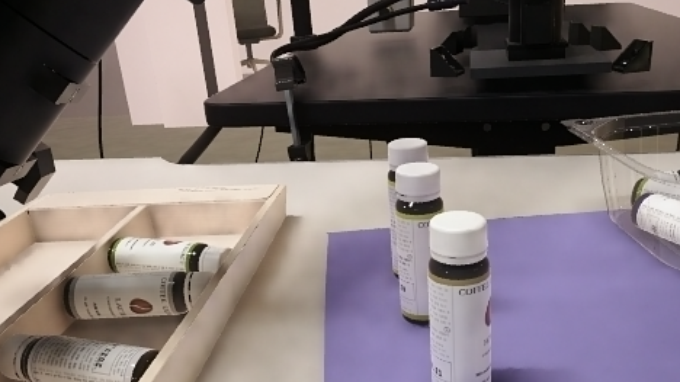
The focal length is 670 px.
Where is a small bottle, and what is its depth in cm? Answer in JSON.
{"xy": [455, 368], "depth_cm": 26.0}
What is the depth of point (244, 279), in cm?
39.1
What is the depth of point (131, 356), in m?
0.282
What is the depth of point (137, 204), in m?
0.470
